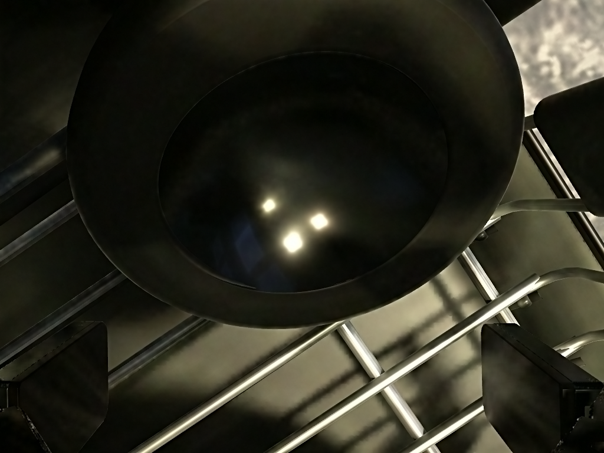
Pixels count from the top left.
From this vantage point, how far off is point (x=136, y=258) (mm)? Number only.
111
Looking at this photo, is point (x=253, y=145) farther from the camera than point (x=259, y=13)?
Yes.
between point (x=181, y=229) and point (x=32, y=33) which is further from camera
point (x=181, y=229)
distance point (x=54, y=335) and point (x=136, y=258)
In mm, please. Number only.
22
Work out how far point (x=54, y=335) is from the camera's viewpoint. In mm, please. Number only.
103
